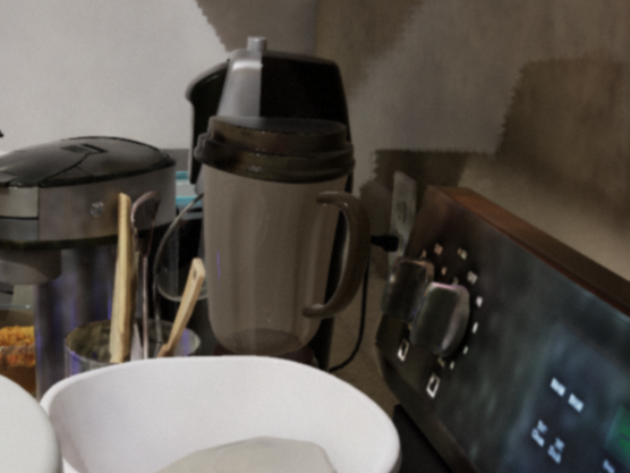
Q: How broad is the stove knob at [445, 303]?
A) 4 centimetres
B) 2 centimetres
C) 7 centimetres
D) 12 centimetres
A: A
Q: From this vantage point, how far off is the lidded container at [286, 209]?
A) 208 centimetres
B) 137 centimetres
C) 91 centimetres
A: C
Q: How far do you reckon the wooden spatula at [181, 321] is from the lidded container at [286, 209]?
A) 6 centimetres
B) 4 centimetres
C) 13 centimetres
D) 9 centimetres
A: C
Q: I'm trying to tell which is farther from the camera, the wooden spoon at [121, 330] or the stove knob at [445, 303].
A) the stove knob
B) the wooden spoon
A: B
